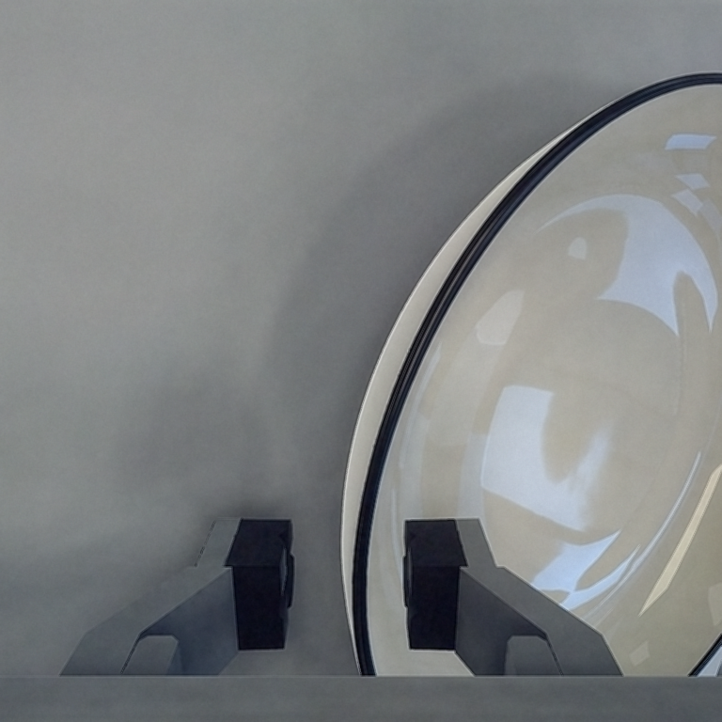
distance from camera to the spot at 223,248 in cm? Roughly 10.9 cm.
is the spot at 39,447 nearer to camera compared to the spot at 637,700
True or false? False
Work out how far the spot at 39,447 is from the spot at 223,248. In cm, please. Around 4.8 cm, point to point.
Tell me the distance between the camera and the spot at 671,429. In cm, please. Looks like 18.8 cm.
Estimate the real-world distance between the spot at 386,575 and the spot at 720,316. In cm, please. About 13.6 cm apart.
